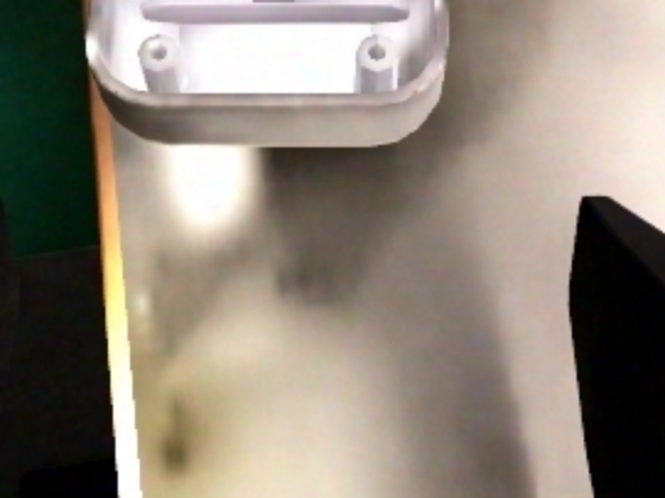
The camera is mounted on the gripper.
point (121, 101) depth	5.6 inches
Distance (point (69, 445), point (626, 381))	22.6 inches
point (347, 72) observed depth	6.2 inches
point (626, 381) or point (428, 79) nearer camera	point (626, 381)
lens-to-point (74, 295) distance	27.2 inches
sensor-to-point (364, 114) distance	5.5 inches
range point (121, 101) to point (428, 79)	1.4 inches
